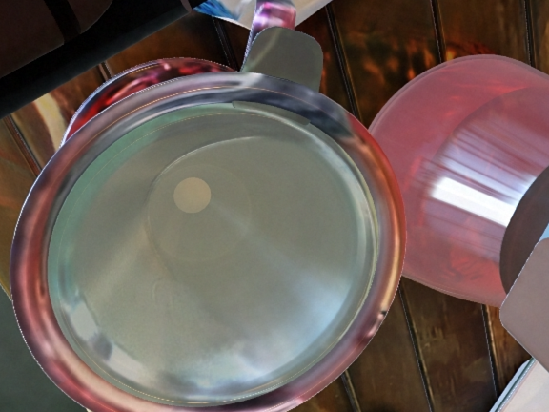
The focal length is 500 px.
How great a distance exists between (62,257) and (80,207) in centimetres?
1.6

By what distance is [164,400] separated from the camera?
0.160m

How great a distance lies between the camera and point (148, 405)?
0.159m

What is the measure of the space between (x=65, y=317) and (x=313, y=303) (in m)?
0.083

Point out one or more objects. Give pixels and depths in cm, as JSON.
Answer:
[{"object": "coffee filter", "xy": [257, 284], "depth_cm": 19.2}, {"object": "red coffee dripper", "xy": [64, 366], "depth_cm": 14.2}]

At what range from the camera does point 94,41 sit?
22 millimetres

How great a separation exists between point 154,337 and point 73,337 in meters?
0.033

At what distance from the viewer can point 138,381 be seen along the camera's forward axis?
157 mm

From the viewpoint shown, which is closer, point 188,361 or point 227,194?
point 188,361

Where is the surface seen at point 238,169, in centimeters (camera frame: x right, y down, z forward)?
(-1.4, -1.4, 18.6)

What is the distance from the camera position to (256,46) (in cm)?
13.1

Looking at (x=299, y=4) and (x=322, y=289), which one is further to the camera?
(x=299, y=4)

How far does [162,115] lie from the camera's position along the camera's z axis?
13.1cm

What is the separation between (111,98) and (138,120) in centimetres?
8.6

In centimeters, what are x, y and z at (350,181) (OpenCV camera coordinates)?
(2.3, -0.7, 15.3)

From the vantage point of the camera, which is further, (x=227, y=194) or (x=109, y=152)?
(x=227, y=194)

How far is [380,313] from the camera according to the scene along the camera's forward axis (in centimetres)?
17.0

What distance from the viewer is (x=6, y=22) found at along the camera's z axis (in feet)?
0.058
